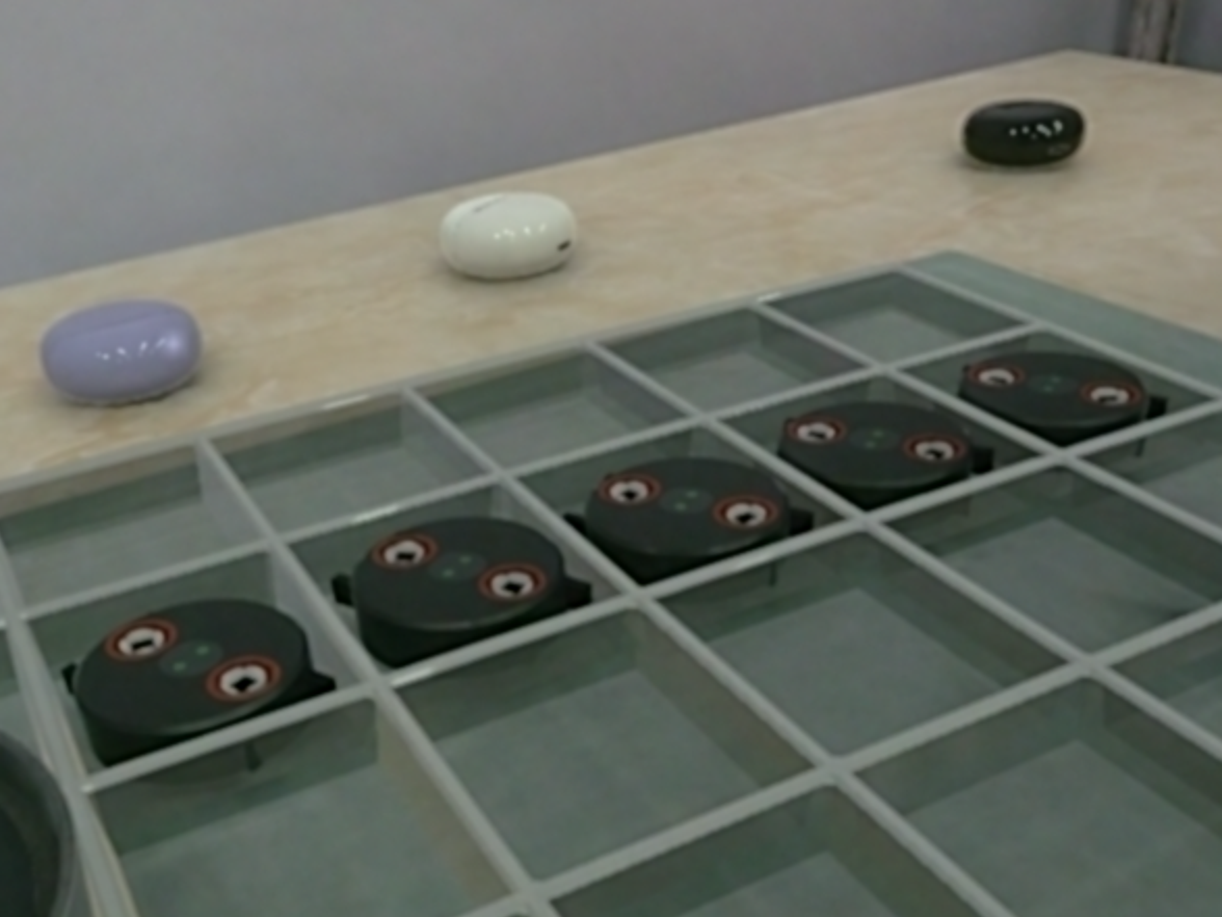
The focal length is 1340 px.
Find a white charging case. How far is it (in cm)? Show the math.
Position in the image: (526, 219)
Opposite edges: (440, 234), (575, 234)
Size in the image = 575 - 440 = 135 px
Actual size ≈ 4.9 cm
Depth = focal length * actual size / size in the image = 1340 * 4.9 / 135 = 48.6 cm
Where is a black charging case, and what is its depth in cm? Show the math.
Position in the image: (1044, 132)
Opposite edges: (960, 134), (1086, 134)
Size in the image = 1086 - 960 = 126 px
Actual size ≈ 4.9 cm
Depth = focal length * actual size / size in the image = 1340 * 4.9 / 126 = 52.1 cm
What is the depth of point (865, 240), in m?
0.495
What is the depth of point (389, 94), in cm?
58.4
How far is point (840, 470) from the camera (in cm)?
30.3
